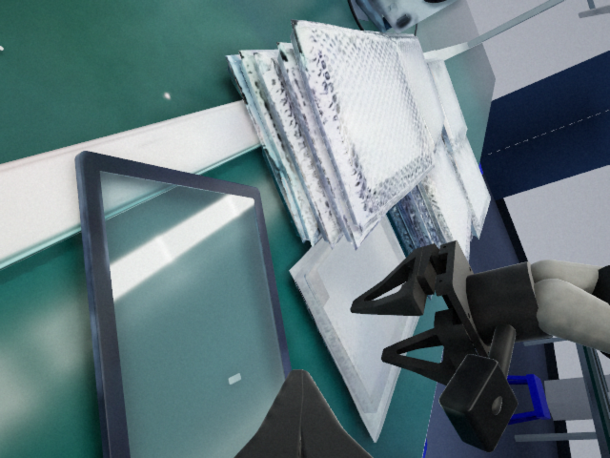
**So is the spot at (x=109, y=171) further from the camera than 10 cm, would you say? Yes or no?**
Yes

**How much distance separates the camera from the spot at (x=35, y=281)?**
About 21.4 cm

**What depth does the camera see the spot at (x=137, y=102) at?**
About 30.6 cm

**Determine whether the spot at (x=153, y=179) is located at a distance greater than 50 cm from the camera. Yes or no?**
No

